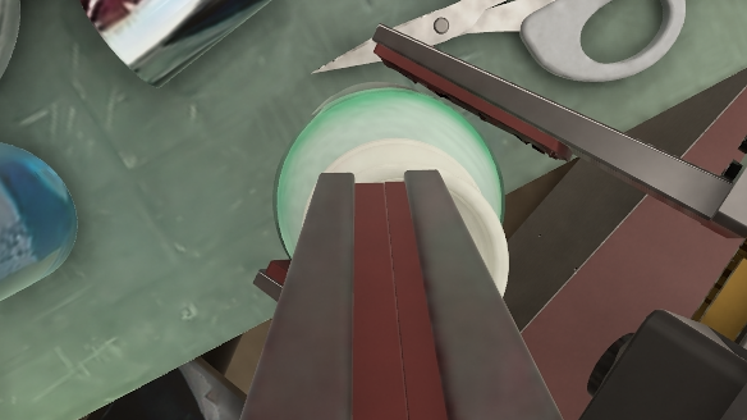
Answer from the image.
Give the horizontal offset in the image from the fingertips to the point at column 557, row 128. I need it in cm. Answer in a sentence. For the fingers to line up with the point at column 557, row 128, the hand should shift 3 cm to the right.
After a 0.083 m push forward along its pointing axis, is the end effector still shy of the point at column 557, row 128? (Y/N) N.
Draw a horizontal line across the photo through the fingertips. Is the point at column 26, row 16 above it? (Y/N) Y.
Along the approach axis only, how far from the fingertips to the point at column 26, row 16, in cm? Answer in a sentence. The remaining forward travel before the fingers are even with the point at column 26, row 16 is 21 cm.
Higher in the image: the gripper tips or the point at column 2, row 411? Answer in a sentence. The gripper tips are higher in the image.
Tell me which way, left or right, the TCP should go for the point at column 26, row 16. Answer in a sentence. Aligning the TCP with the point at column 26, row 16 requires a shift to the left.
